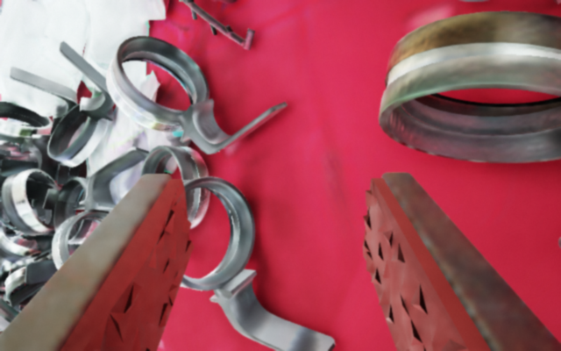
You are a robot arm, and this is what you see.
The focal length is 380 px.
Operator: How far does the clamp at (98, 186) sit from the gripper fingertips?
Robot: 349 mm
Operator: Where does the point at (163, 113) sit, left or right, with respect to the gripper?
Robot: left
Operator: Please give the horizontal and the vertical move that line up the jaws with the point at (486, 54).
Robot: 57 mm right, then 25 mm up
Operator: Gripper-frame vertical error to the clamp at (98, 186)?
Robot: 122 mm down
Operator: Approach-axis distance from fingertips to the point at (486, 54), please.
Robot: 44 mm
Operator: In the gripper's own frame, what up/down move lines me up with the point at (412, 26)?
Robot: 29 mm up
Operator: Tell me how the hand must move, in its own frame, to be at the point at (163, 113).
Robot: 79 mm left, then 29 mm down, then 194 mm forward
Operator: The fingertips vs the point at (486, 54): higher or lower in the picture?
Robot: lower
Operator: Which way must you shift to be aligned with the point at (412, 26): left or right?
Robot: right
